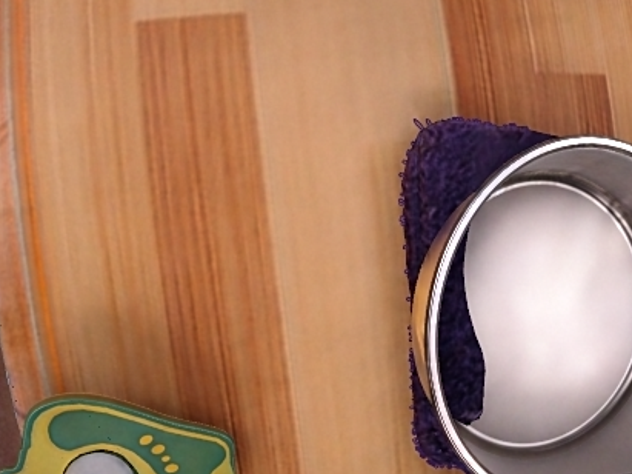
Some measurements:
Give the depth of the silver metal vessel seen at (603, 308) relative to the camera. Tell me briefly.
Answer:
About 17.0 centimetres from the camera.
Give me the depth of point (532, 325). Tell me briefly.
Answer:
About 16.5 centimetres from the camera.
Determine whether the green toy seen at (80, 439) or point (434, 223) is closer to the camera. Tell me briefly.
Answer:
The nearer one is the green toy seen at (80, 439).
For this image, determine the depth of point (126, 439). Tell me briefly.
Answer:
13.3 centimetres, roughly.
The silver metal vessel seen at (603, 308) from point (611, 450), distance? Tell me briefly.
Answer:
About 4.4 centimetres.
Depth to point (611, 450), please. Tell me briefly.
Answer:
The camera is 15.5 centimetres from point (611, 450).
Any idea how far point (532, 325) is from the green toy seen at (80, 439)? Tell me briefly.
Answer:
I'd say 12.6 centimetres.
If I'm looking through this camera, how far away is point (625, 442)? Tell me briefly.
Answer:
That's 15.5 centimetres.
